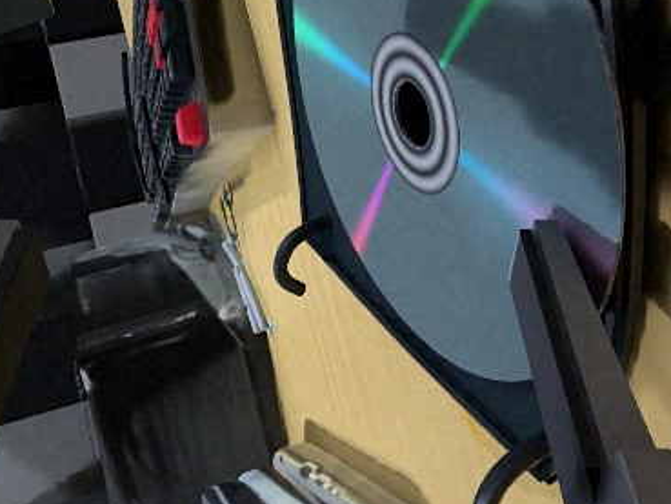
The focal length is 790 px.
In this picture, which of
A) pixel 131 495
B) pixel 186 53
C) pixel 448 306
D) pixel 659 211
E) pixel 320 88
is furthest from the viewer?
pixel 131 495

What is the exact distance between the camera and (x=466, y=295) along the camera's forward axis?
0.566ft

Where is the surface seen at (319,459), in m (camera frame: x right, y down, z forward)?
(-0.008, 0.100, 0.392)

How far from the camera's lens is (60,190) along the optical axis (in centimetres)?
185.7

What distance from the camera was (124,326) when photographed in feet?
1.62

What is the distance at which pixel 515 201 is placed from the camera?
0.476ft

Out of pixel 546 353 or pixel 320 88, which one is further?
pixel 320 88

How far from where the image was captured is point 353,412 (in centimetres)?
33.8

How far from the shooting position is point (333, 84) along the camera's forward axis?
0.20m

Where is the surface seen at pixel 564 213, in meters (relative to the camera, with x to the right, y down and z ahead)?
(0.039, -0.007, 0.134)

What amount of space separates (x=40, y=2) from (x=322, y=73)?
0.35 meters

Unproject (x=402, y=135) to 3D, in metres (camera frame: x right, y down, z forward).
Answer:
(0.015, -0.026, 0.176)

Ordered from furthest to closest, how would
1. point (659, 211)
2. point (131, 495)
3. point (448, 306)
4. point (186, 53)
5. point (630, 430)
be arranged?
point (131, 495), point (186, 53), point (448, 306), point (659, 211), point (630, 430)

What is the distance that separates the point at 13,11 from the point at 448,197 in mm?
416

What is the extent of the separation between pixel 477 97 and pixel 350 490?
0.738 ft

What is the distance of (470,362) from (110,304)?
15.21 inches

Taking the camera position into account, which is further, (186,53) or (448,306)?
(186,53)

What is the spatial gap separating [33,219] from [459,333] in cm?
183.0

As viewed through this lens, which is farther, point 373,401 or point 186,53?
point 186,53

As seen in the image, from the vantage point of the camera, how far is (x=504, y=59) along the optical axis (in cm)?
13.5

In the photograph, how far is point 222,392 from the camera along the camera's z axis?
0.49 meters

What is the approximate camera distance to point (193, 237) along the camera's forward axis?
586 mm
